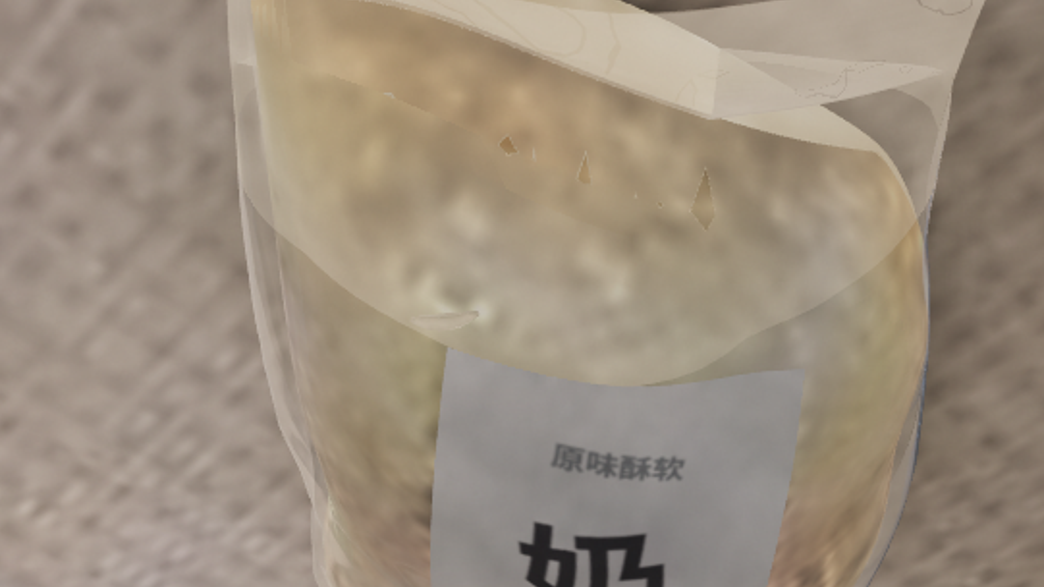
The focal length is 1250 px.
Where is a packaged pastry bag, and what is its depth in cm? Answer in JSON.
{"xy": [514, 211], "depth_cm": 14.1}
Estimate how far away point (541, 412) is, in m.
0.147
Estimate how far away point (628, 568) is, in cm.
16.0
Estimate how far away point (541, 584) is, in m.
0.163
